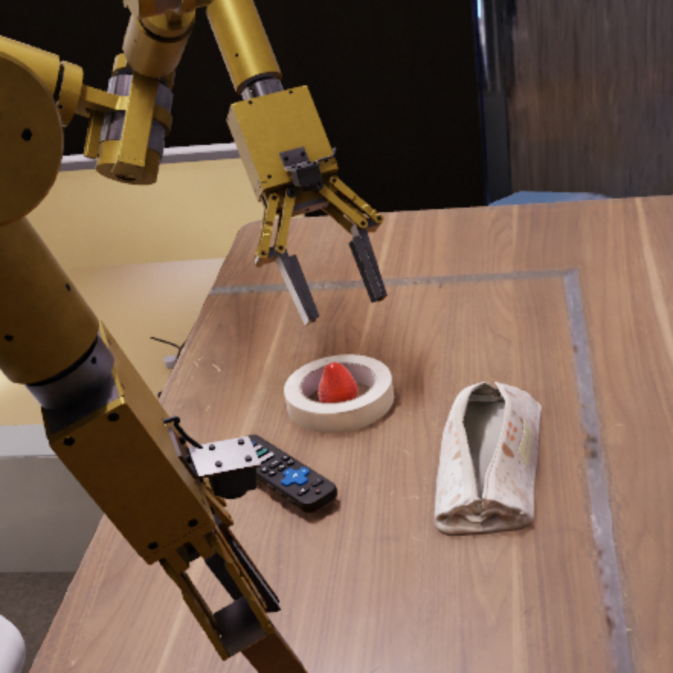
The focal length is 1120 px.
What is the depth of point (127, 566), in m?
1.00
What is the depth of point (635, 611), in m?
0.89
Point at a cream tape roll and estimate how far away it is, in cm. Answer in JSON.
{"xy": [302, 417], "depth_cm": 115.1}
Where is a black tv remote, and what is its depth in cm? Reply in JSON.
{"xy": [286, 472], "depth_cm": 106.2}
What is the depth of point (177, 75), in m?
2.74
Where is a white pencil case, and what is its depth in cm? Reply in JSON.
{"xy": [479, 490], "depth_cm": 104.0}
